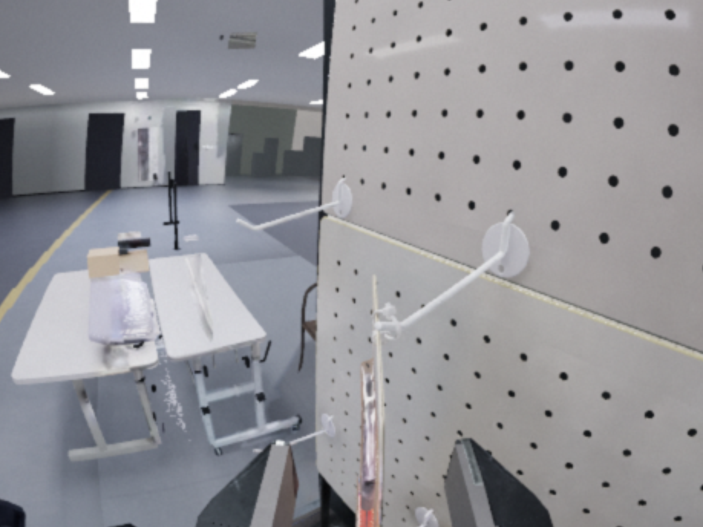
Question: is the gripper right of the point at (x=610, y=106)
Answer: no

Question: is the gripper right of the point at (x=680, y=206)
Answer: no

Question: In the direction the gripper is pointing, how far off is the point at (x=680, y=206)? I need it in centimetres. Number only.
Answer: 3.0

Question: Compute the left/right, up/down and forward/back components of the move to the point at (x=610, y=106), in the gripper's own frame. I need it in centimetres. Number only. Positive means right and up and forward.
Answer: (11.9, 13.3, 6.4)

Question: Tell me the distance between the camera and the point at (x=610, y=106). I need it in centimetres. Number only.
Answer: 13.7

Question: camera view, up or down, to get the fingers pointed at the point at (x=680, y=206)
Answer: up

